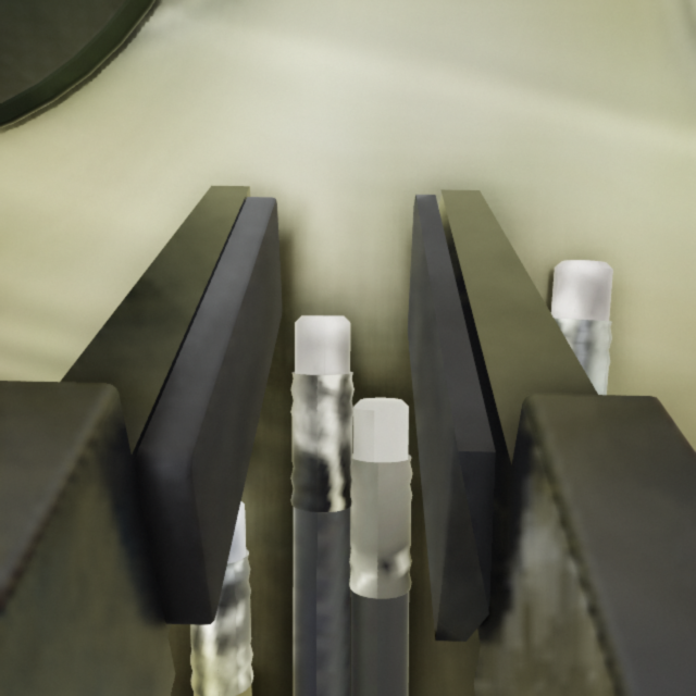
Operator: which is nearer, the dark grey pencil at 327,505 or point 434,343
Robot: point 434,343
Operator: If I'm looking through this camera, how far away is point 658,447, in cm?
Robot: 3.1
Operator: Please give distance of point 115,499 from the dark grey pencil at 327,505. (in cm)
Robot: 4.9
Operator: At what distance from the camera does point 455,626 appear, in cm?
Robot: 4.4
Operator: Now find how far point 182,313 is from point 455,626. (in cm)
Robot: 2.8
